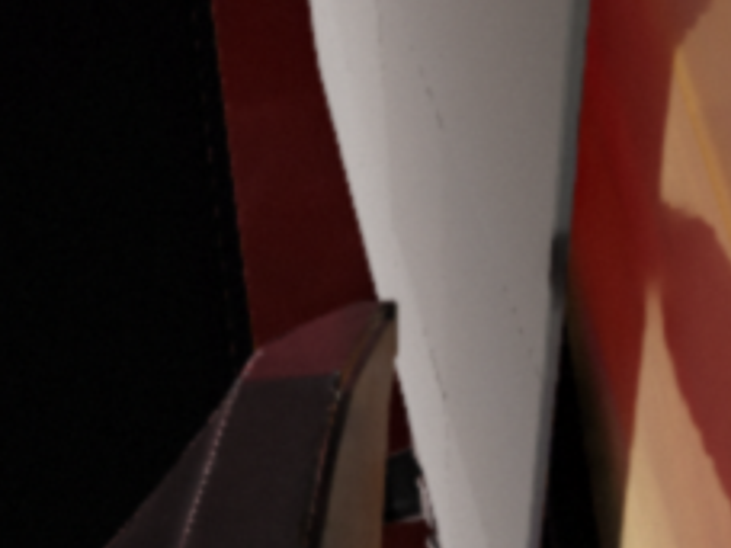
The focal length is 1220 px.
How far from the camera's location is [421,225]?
231 millimetres

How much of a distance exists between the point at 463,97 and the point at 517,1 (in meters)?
0.040

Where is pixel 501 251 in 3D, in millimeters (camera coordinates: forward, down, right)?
(164, -3, 18)

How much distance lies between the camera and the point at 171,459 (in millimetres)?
524

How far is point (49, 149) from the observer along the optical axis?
577mm

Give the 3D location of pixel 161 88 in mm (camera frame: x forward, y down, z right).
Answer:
(589, -89, -97)

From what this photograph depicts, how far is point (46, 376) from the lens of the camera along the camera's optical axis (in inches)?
21.17

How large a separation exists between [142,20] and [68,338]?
0.535ft

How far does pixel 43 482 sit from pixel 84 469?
0.017 m

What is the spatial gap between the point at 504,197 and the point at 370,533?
75mm

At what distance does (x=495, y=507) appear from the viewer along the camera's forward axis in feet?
0.672

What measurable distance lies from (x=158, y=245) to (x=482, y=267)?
1.310 ft

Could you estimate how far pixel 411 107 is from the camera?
216 millimetres

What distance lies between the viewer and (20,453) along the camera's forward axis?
52.4 cm

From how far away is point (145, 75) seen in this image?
0.591m

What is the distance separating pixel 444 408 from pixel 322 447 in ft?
0.569

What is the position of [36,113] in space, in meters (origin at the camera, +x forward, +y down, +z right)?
(0.582, -0.076, -0.154)

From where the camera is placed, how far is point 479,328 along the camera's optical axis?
0.190 m
